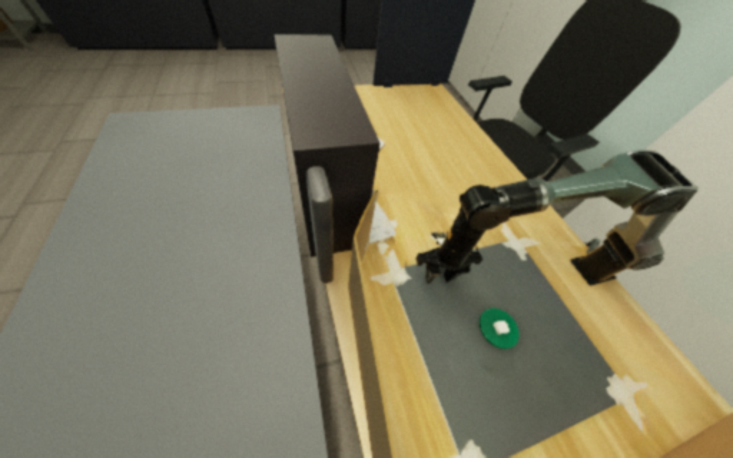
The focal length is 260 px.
The depth at the green lid @ (490, 331) is 0.577 m.
Comparing the surface at (448, 142) with the surface at (537, 171), the nearer to the camera is the surface at (448, 142).
From the camera's viewpoint, the closer of the surface at (37, 265) and the surface at (713, 334) is the surface at (37, 265).
The surface at (619, 334) is at a depth of 0.609 m.
The vector from the surface at (380, 50) to the green lid @ (490, 331) has a length of 1.097 m.
Going straight from the surface at (37, 265) to the surface at (713, 334) covers 2.342 m.
